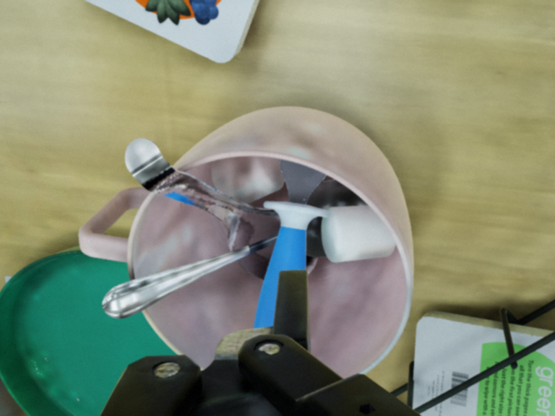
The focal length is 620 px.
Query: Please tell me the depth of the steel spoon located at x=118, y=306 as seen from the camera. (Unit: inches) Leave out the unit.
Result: 11
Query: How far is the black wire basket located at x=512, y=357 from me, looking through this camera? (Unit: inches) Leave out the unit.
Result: 12
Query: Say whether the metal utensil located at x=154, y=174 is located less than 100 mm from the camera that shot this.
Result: no
